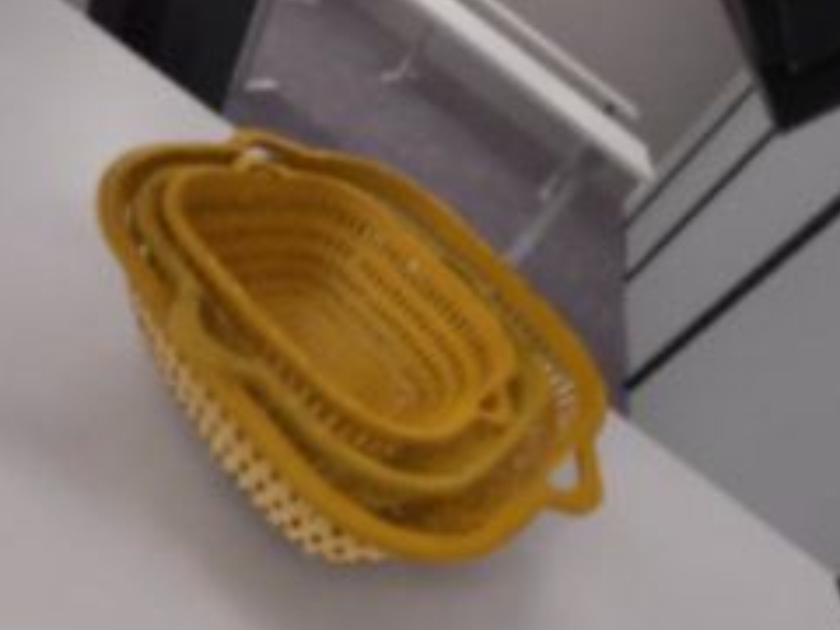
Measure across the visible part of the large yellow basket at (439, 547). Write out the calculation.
Physical size ≈ 19.0 cm
Opposite edges: (141, 147), (522, 528)
Size in pixels = √((522 − 141)² + (528 − 147)²) = 539 px
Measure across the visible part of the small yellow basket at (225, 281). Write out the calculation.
Physical size ≈ 13.7 cm
Opposite edges: (208, 168), (466, 426)
Size in pixels = √((466 − 208)² + (426 − 168)²) = 365 px
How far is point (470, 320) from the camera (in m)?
0.270
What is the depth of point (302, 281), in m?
0.280
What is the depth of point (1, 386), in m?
0.184
